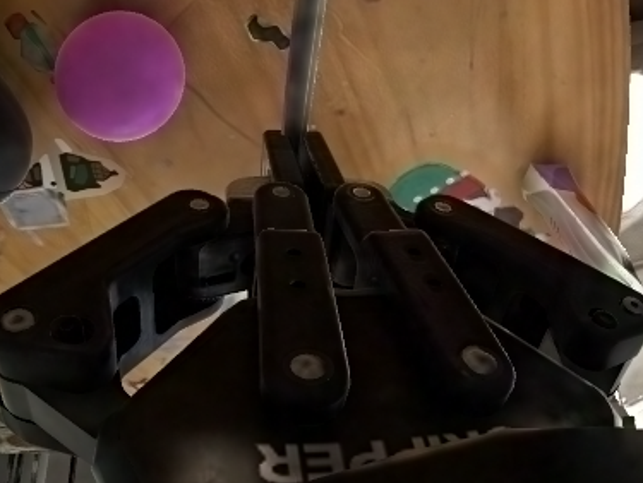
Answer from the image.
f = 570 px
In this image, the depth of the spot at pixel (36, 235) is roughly 11 in.
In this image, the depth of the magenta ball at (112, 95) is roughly 7 in.
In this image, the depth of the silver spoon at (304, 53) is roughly 6 in.
